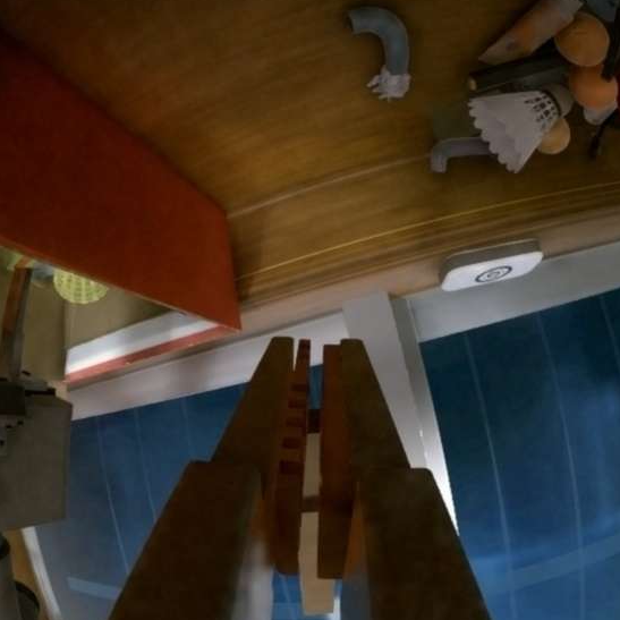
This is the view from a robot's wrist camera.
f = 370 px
Work out how far the white shuttlecock at <514, 133> is from the camera's viewpoint. Tell me briefly.
202 mm, roughly.

Depth to the orange ball at <585, 45>, please. Tell me briefly.
Approximately 142 mm.

Can you measure the orange ball at <585, 45> to the white shuttlecock at <514, 133>? Tell me briefly.
Roughly 81 mm.

Give an estimate of the distance between the spot at <0, 173> and the spot at <402, 127>. Tell me briefly.
Somewhere around 266 mm.

closest to cam between the spot at <261, 204> and the spot at <58, 494>? Tell me briefly.
The nearer one is the spot at <58, 494>.

depth from camera for the spot at <0, 173>
Tell me briefly.
It's 113 mm away.

